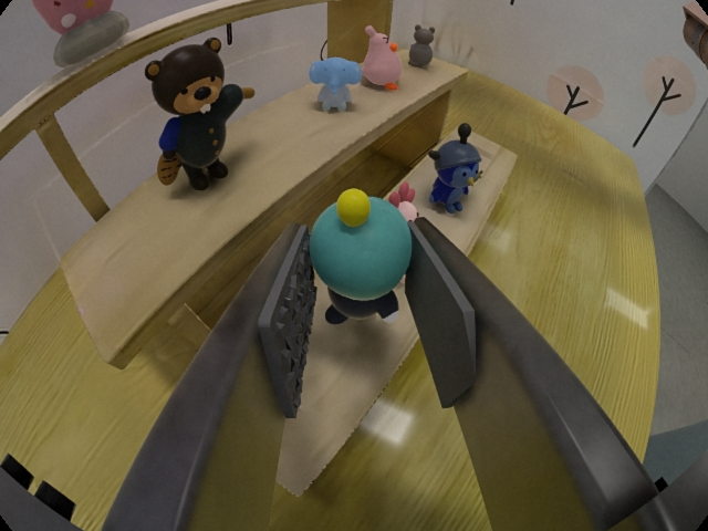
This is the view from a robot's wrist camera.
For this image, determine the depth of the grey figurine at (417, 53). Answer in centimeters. 17.7 centimeters
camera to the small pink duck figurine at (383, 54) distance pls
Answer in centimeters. 14.3 centimeters
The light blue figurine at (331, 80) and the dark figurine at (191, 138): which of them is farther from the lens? The light blue figurine
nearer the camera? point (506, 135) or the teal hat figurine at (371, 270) The teal hat figurine at (371, 270)
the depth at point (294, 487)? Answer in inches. 3.8 inches
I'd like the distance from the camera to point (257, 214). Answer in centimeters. 9.9 centimeters
